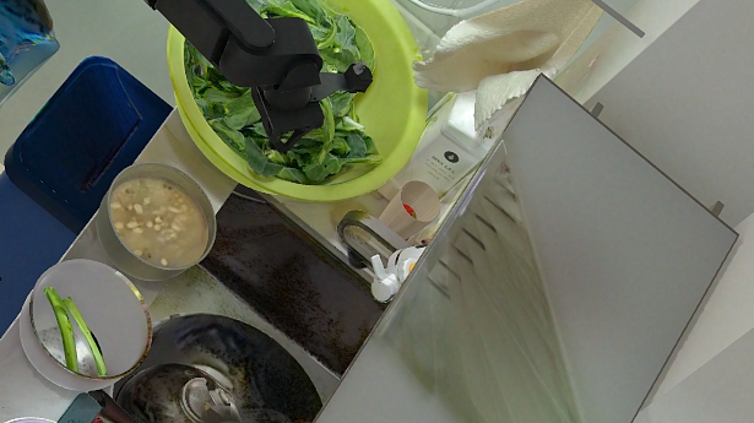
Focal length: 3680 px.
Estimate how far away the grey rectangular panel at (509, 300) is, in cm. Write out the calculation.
Real size ≈ 30.6 cm
Edges: (426, 247), (649, 391)
Size in the image = √((649 − 426)² + (391 − 247)²) = 265 px
Depth = focal length × real size / size in the image = 3680 × 30.6 / 265 = 424.9 cm
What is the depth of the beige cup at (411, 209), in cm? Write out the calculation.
Real size ≈ 5.7 cm
Edges: (394, 195), (429, 223)
Size in the image = √((429 − 394)² + (223 − 195)²) = 45 px
Depth = focal length × real size / size in the image = 3680 × 5.7 / 45 = 466.1 cm
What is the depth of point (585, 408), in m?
4.097
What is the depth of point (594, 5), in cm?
435.0
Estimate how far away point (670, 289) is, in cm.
423.4
